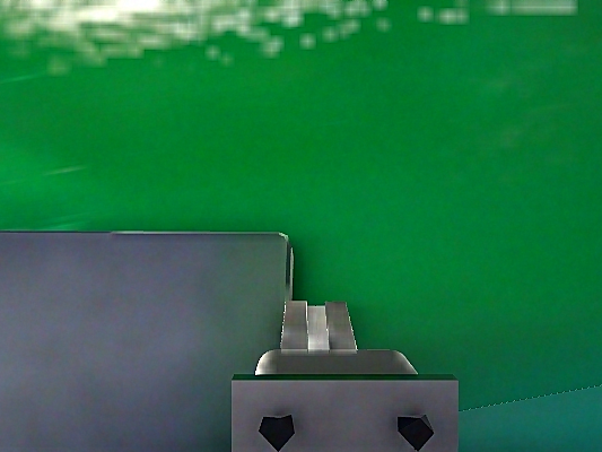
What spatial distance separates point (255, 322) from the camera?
149 mm

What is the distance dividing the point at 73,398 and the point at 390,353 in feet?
0.40

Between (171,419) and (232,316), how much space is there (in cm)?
3.7

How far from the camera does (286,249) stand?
0.16 metres

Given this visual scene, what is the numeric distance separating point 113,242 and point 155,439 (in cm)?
7.0

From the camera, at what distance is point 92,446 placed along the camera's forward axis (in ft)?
0.45

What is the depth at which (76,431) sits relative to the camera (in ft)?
0.45

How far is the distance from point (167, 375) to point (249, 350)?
28 millimetres

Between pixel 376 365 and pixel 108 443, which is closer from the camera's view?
pixel 376 365

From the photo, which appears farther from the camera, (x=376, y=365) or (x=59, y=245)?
(x=59, y=245)

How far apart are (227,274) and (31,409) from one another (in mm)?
76

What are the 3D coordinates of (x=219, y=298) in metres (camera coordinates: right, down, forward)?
(-0.029, 0.026, 0.152)

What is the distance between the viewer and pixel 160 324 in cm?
14.9

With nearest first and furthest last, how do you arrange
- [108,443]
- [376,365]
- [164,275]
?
[376,365], [108,443], [164,275]

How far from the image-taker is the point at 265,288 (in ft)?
0.50

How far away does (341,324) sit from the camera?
126 millimetres

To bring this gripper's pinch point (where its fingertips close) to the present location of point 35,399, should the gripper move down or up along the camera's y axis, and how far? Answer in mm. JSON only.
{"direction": "down", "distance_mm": 20}

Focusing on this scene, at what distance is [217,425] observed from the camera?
13.7 centimetres

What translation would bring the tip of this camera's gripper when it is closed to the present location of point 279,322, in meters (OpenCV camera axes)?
(-0.012, -0.004, 0.006)

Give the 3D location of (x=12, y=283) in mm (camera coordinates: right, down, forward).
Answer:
(-105, 21, 157)

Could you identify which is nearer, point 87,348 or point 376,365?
point 376,365

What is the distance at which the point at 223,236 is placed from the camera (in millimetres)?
161

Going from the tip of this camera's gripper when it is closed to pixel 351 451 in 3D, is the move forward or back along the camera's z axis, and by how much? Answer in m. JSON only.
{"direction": "back", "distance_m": 0.091}

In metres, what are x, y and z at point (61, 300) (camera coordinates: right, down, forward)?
(-0.085, 0.026, 0.154)

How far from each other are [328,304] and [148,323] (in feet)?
0.21

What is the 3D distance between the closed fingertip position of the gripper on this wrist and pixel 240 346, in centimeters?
2.6

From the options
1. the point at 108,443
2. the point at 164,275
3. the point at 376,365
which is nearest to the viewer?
the point at 376,365
